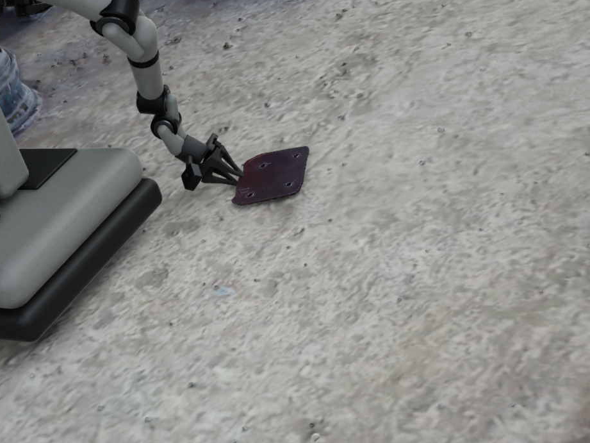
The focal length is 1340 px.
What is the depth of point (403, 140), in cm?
284.4
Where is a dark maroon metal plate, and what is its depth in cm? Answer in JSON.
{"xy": [285, 172], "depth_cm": 285.5}
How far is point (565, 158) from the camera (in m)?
2.592
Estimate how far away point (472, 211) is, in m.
2.527
